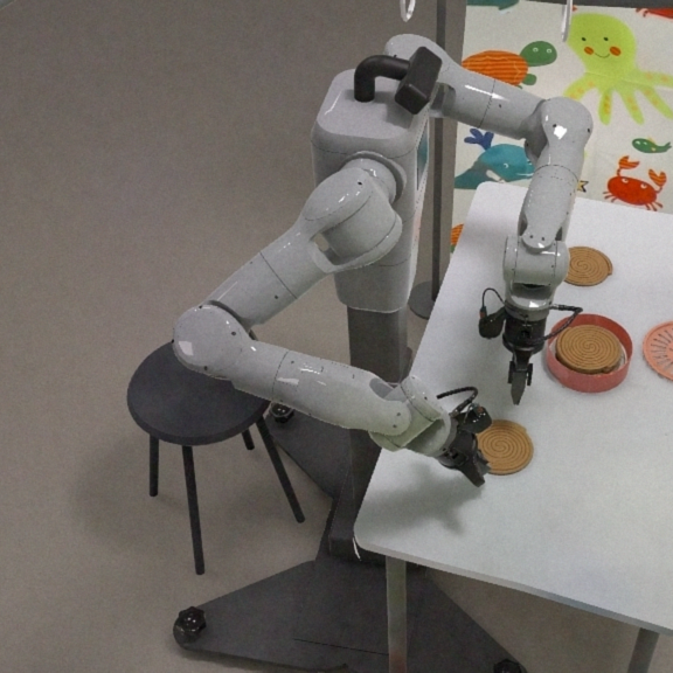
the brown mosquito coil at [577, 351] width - 12 cm.
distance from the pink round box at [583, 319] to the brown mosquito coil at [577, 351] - 8 cm.
